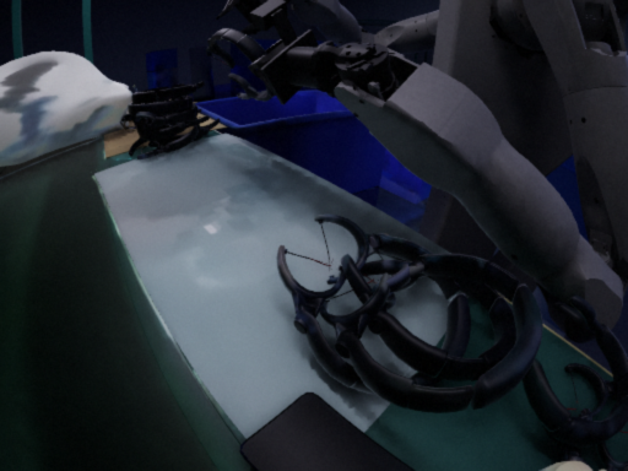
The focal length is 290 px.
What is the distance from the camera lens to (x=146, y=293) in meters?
0.29

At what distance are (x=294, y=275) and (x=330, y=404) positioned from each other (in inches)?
6.04

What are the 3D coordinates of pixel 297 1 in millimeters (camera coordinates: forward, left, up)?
(496, 36, 503)

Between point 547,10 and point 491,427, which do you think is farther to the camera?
point 547,10

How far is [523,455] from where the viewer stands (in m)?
0.15

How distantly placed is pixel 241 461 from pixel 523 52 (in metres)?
0.70

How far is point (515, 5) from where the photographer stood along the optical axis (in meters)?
0.28

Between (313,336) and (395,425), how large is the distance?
0.328ft

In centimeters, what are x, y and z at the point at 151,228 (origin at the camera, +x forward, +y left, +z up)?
(38.2, 23.5, 1.0)

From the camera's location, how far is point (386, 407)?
8.15 inches

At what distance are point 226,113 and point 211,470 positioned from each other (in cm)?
133.8

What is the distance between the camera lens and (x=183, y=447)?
16.8 cm

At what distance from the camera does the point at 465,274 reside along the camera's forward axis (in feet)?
0.86

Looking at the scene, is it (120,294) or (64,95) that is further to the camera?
(64,95)

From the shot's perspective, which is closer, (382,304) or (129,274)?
(382,304)

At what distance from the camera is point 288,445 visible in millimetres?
170

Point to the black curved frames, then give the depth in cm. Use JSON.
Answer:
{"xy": [610, 347], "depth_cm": 19.0}

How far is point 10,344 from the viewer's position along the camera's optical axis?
0.19 meters
